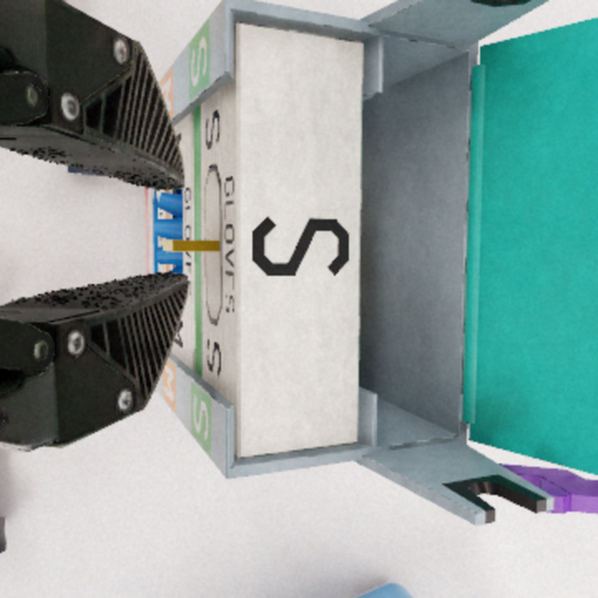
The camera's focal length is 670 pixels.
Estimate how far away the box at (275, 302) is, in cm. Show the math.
True size ≈ 13.9 cm
Edges: (273, 454), (279, 28)
Size in the image = √((279 − 273)² + (454 − 28)²) = 426 px
Depth = focal length × true size / size in the image = 670 × 13.9 / 426 = 21.9 cm
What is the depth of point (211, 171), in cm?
24.0
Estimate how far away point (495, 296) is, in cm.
23.8
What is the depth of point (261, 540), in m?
0.48
